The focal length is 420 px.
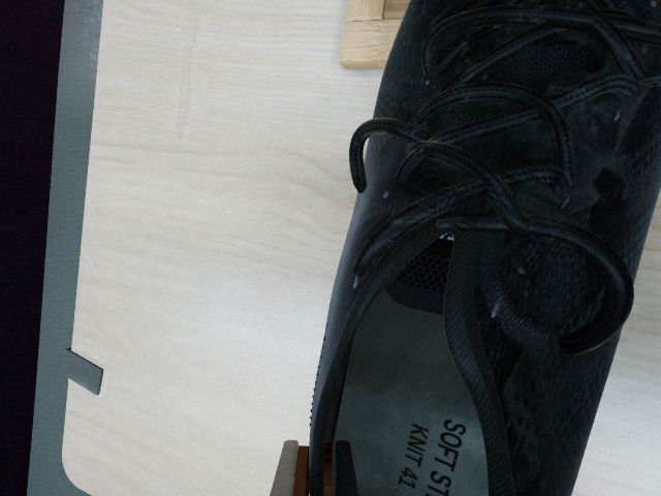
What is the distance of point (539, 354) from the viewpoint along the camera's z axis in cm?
7.6

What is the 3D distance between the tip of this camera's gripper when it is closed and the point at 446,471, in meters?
0.053

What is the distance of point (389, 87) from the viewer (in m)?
0.146

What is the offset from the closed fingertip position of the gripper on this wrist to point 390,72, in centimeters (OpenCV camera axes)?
(2.5, -12.3, 2.8)

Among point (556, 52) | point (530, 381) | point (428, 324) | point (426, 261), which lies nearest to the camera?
point (530, 381)

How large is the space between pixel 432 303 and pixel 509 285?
0.184 feet

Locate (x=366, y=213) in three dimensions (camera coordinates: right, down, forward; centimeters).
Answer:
(0.8, -0.8, 10.0)

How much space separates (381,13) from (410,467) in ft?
0.674

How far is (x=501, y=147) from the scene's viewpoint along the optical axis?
3.63 inches

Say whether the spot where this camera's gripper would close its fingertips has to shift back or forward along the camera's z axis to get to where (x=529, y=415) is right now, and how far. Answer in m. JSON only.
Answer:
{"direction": "back", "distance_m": 0.045}

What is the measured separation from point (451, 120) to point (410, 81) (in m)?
0.037

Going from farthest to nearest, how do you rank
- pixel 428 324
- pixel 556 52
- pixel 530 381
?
pixel 428 324 → pixel 556 52 → pixel 530 381

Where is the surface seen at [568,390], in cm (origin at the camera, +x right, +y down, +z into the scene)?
(4.9, 2.9, 8.7)

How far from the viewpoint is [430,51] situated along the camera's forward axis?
0.115 metres

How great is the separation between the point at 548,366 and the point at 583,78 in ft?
0.211

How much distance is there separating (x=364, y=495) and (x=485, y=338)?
115 mm

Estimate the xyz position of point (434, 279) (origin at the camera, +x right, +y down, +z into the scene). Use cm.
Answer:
(3.1, 0.9, 12.5)

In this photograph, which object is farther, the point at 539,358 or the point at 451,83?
the point at 451,83

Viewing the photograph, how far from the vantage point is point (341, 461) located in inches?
4.39

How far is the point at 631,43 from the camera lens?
0.315 feet

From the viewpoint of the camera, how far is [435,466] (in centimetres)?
14.8

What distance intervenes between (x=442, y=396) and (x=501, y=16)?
116 millimetres

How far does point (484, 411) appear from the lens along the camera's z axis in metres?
0.068

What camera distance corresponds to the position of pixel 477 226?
77 millimetres

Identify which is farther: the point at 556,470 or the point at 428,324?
the point at 428,324
